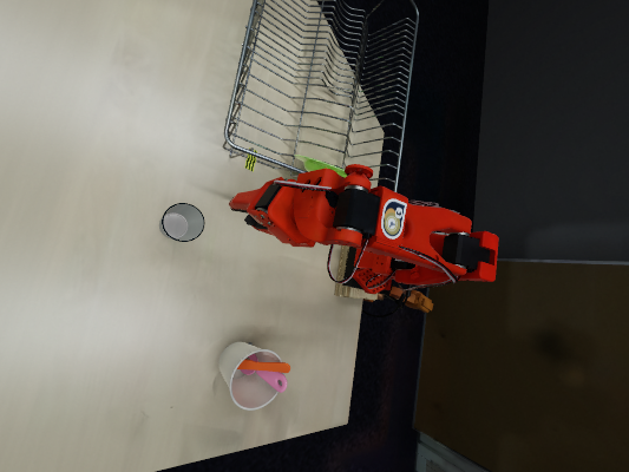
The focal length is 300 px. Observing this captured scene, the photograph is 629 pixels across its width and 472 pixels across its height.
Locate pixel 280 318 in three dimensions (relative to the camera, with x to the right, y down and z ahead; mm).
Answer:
(-53, 134, 503)

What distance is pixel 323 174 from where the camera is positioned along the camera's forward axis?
0.855 feet

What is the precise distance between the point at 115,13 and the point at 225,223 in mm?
290

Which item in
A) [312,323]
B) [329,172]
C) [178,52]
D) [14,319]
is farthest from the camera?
[312,323]

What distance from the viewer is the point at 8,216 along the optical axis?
33.9 cm

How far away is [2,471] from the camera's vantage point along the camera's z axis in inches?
13.01

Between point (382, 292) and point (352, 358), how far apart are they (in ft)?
0.48

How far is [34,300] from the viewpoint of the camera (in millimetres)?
347

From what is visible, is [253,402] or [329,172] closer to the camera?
[329,172]

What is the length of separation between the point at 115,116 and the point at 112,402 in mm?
347

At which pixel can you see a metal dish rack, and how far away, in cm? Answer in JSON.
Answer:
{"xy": [233, 103], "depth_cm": 37.2}

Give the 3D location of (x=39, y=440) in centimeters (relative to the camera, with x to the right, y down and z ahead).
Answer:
(-29.2, 21.9, 34.6)

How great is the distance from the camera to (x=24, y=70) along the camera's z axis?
0.35m

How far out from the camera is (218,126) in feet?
1.51

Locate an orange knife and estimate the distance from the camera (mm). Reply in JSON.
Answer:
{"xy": [282, 366], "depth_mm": 401}

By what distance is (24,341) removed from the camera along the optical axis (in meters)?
0.34

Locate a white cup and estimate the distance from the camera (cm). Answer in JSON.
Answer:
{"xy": [254, 386], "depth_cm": 43.2}

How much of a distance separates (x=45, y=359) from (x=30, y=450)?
9.3cm

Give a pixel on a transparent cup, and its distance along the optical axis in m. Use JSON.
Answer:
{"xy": [179, 228], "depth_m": 0.424}

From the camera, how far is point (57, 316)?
35.6 centimetres

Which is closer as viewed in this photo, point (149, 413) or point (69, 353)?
point (69, 353)
